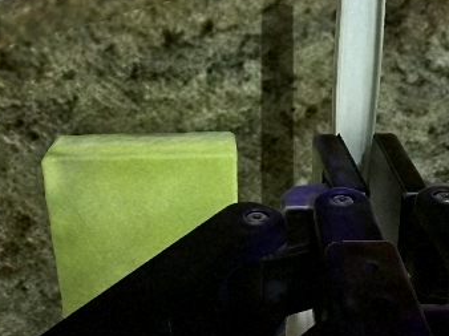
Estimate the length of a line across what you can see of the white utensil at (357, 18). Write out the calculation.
Actual span ≈ 1.2 cm
Edges: (336, 18), (383, 20)
Span in pixels = √((383 − 336)² + (20 − 18)²) = 47 px
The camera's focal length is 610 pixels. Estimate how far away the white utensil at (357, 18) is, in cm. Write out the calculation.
Depth = focal length × actual span ÷ span in pixels = 610 × 1.2 ÷ 47 = 15.6 cm
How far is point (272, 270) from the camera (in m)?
0.117
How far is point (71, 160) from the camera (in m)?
0.209
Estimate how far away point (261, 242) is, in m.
0.113
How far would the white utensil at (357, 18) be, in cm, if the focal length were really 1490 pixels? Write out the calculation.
Depth = focal length × actual span ÷ span in pixels = 1490 × 1.2 ÷ 47 = 38.0 cm
